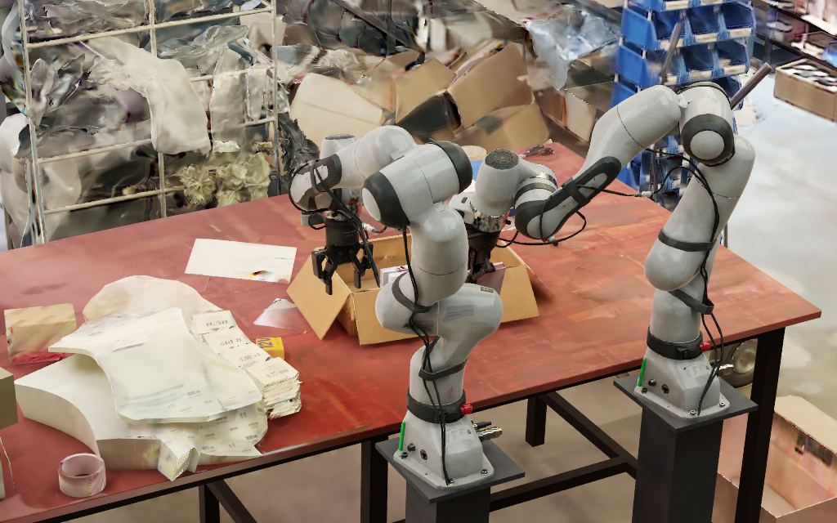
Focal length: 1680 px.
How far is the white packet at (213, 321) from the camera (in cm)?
387.7
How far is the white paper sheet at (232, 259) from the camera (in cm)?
445.3
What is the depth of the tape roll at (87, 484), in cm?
332.3
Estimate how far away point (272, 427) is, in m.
3.618
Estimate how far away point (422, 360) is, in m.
3.392
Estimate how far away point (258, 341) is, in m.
3.901
